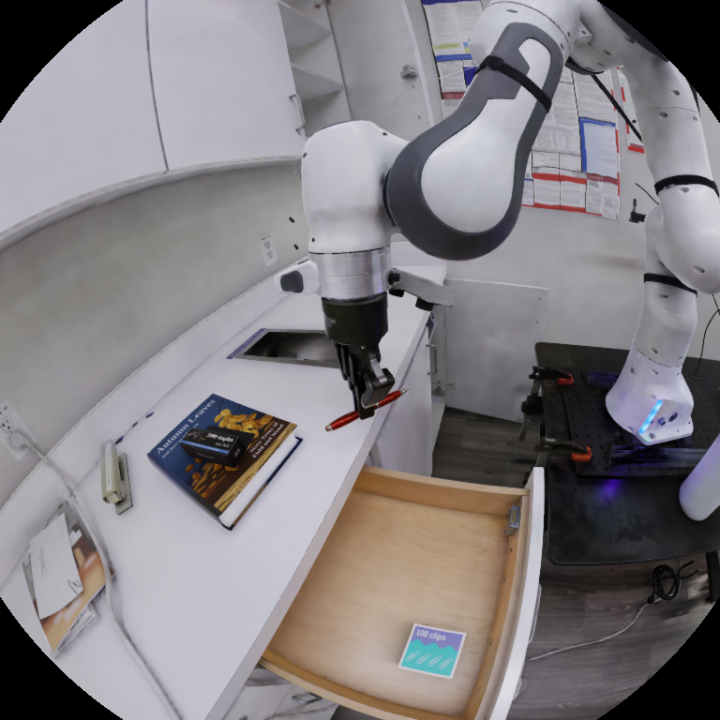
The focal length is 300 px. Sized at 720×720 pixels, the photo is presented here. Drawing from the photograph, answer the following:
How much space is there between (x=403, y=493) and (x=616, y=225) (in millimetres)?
1210

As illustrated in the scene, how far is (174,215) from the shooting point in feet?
2.160

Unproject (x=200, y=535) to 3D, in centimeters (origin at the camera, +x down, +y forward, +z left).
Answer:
(25.7, 33.8, 23.4)

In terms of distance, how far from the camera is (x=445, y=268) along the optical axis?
1.149 meters

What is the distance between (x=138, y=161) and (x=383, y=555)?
749mm

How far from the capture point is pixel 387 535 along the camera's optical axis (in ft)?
1.507

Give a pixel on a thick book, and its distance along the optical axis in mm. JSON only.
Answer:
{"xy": [237, 488], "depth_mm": 361}

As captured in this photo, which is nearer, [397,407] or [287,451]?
[287,451]

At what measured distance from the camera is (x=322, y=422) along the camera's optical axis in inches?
20.10

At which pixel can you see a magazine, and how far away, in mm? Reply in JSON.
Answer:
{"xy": [95, 564], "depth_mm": 254}

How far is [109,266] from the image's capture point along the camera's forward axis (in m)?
0.511

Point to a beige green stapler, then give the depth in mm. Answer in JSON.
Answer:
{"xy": [114, 464], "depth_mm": 413}

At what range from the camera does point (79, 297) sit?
17.72 inches

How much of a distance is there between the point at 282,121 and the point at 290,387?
2.130 feet

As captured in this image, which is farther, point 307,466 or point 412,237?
point 307,466

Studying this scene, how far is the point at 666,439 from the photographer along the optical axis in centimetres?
31.7

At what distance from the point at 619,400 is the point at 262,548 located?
629mm

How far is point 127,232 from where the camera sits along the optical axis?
536 millimetres

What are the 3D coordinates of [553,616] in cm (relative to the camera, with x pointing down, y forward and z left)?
(93.0, 62.0, -70.2)

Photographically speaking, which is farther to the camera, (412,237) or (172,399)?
(172,399)
